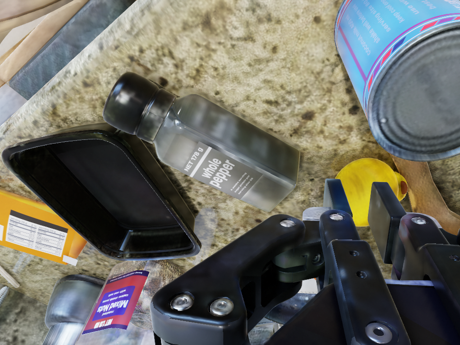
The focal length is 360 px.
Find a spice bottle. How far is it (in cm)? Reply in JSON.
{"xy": [224, 153], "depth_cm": 30.1}
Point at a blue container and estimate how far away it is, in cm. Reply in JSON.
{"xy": [420, 70], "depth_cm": 16.5}
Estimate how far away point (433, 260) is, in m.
0.097
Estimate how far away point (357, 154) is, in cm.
35.6
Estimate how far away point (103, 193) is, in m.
0.449
